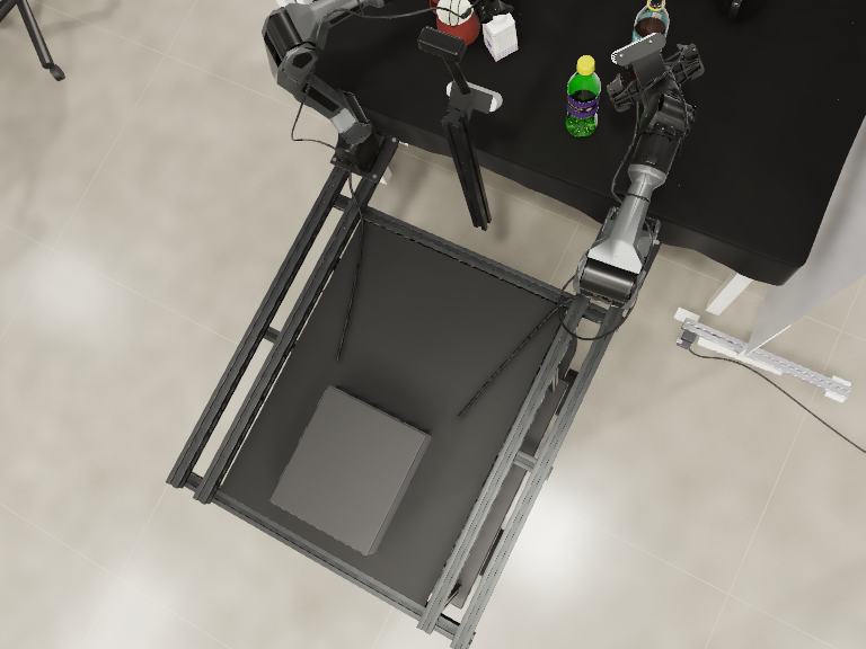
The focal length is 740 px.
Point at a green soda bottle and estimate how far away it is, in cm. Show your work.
Pixel: (582, 97)
Opposite edges: (567, 95), (599, 96)
Size in pixels = sqrt((599 - 567)**2 + (96 - 95)**2) = 32 px
Actual size ~ 6.0 cm
Distance from the camera = focal length * actual size / size in pixels = 740 * 6.0 / 32 = 138.8 cm
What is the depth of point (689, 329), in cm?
211.6
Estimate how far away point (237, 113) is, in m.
2.544
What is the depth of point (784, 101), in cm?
147.9
